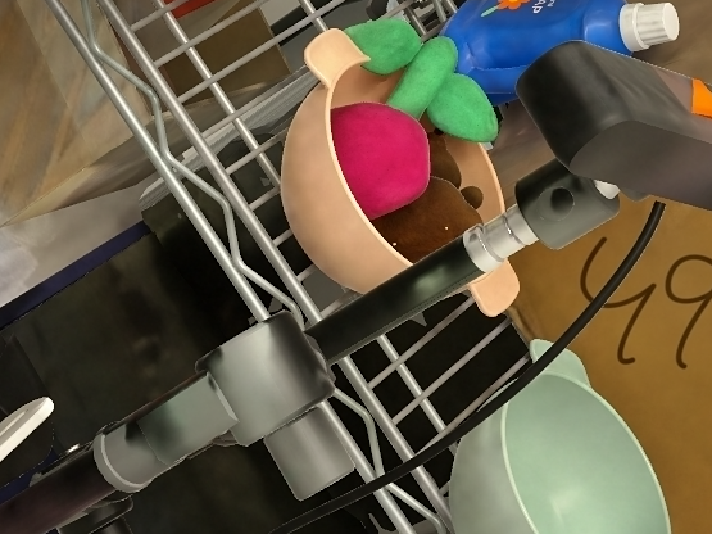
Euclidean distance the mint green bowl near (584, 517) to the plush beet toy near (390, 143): 0.7 ft
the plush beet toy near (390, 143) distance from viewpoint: 5.0 ft
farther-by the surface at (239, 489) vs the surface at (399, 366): 1.5 ft
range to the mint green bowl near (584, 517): 5.1 ft
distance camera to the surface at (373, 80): 5.1 ft
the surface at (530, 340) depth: 5.3 ft
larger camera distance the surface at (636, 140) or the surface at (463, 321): the surface at (463, 321)
